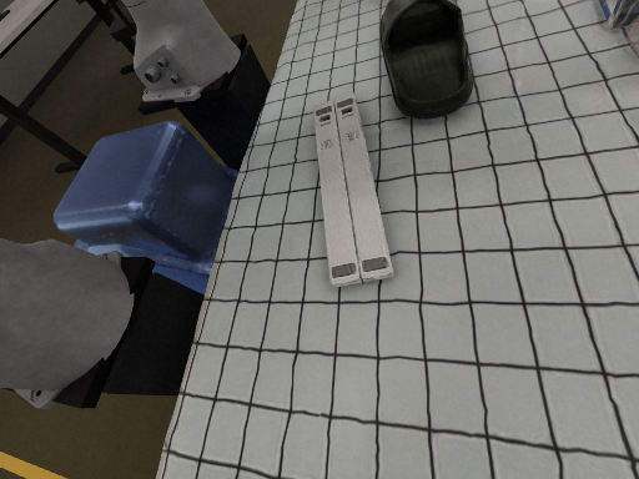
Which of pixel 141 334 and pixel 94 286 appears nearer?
pixel 94 286

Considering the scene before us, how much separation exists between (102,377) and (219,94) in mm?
470

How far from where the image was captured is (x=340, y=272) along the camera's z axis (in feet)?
0.90

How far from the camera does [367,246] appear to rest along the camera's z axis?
279mm

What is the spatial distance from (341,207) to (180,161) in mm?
329

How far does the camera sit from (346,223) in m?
0.30

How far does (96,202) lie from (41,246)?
157 mm

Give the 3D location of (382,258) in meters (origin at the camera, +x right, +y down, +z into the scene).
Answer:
(0.057, 0.018, 0.268)

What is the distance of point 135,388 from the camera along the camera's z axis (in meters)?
0.35

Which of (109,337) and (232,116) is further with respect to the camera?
(232,116)

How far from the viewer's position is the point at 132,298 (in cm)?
35.4

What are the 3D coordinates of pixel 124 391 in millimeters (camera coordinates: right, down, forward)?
(-222, 172, 334)

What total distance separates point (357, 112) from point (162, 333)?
379 mm

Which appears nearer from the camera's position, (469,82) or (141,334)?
(469,82)

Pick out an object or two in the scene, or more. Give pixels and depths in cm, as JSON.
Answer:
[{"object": "long white slab", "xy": [353, 174], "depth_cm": 32.5}, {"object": "dark green slipper", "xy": [441, 61], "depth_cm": 37.5}]

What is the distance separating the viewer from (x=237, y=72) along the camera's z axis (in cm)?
56.2

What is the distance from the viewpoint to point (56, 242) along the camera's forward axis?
1.070 feet

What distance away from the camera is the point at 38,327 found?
0.903 ft
